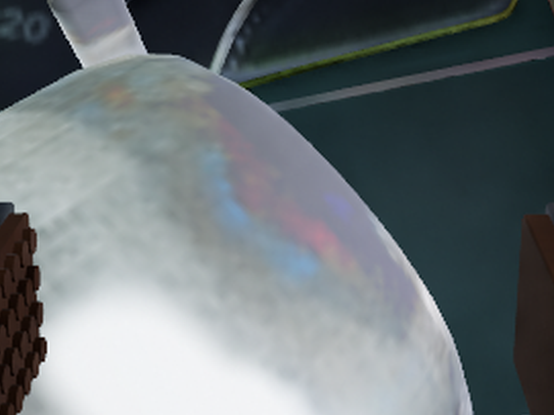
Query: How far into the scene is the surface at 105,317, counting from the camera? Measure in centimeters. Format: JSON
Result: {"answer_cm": 15.1}
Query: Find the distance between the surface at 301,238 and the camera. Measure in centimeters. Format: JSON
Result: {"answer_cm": 16.3}
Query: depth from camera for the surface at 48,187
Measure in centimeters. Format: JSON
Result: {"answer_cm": 16.4}
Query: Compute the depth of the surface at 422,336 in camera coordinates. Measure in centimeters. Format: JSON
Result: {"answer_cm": 17.2}
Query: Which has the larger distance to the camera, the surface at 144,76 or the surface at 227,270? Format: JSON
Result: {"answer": "surface at 144,76"}
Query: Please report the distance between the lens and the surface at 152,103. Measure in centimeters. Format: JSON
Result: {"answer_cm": 17.4}
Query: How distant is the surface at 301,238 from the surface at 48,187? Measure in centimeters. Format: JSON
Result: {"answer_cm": 3.6}
